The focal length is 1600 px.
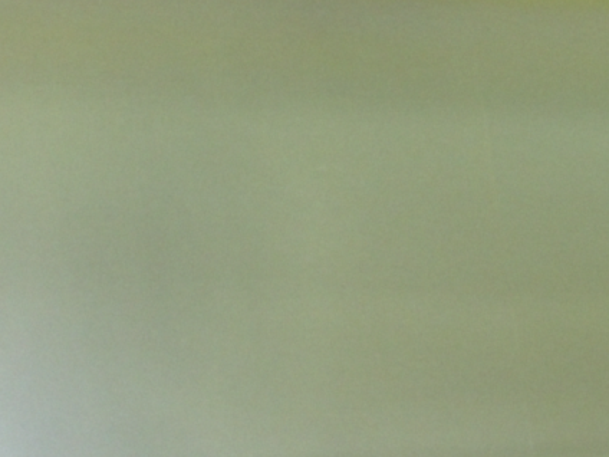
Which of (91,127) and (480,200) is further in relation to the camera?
(480,200)

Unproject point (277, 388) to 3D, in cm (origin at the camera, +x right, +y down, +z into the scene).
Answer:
(-0.4, 2.4, 23.7)

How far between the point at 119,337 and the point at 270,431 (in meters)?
0.026

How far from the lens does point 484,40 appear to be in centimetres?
26.9

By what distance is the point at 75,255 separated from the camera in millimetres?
228

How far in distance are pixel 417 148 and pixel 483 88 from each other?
1.8cm

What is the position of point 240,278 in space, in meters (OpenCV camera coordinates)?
(-0.010, 0.007, 0.239)

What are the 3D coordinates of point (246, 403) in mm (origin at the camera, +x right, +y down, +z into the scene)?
(-9, 25, 234)

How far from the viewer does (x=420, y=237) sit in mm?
254

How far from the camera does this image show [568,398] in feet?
0.847

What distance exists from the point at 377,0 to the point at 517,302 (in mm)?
54

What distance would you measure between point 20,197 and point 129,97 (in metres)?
0.024

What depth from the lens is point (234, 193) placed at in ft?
0.793

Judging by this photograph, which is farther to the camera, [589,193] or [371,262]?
[589,193]

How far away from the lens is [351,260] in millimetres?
247

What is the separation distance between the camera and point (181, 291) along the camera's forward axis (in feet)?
0.767

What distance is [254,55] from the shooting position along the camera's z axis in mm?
249

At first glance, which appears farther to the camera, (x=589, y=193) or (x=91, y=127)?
(x=589, y=193)

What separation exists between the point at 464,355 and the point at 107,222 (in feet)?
0.200

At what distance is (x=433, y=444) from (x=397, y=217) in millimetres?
36

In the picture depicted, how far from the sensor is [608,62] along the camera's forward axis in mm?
280
